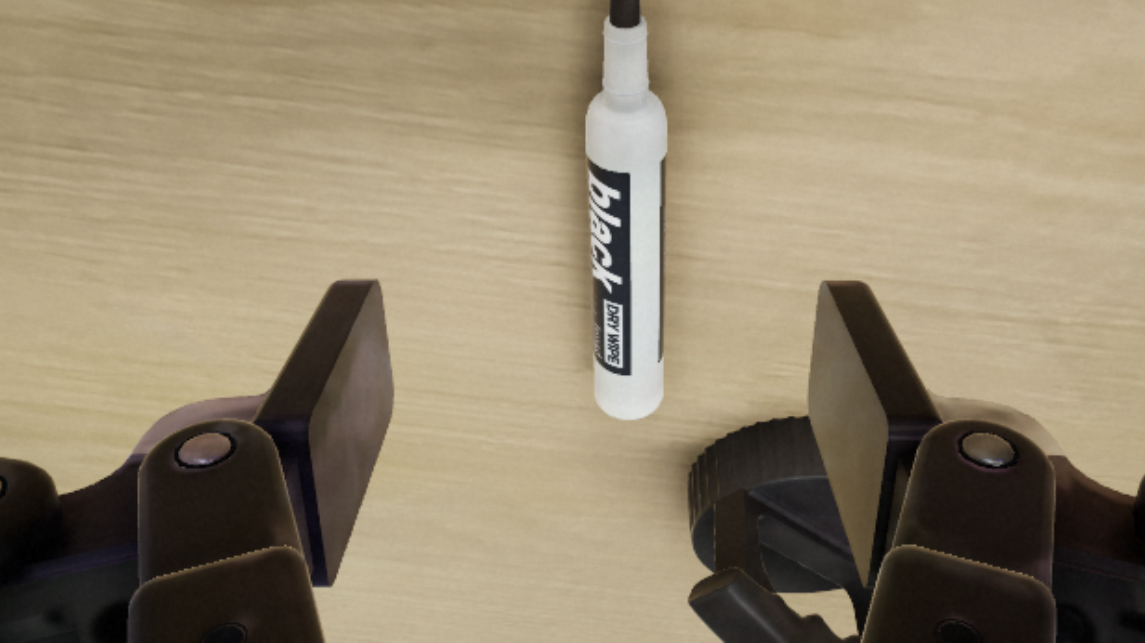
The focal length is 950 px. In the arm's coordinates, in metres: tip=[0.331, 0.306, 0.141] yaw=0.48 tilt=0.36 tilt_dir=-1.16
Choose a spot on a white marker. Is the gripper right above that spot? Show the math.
White marker: at (636, 210)
Spot straight below the gripper: (610, 91)
Error right in the image ≈ 0.005 m
Error up in the image ≈ -0.026 m
Image right, in the arm's axes = (cos(yaw), sin(yaw)) = (cos(0.48), sin(0.48)) = (0.887, 0.462)
Image up, in the arm's axes = (-sin(yaw), cos(yaw)) = (-0.462, 0.887)
Move = error right · image right + error up · image up = 0.005 · (0.887, 0.462) + (-0.026) · (-0.462, 0.887) = (0.016, -0.021) m
New position = tip + move = (0.331, 0.306) + (0.016, -0.021) = (0.347, 0.285) m
Length of the move = √(0.016² + (-0.021)²) = 0.026 m
Lined up (within 0.02 m)? 0.026 ≥ 0.02, so no
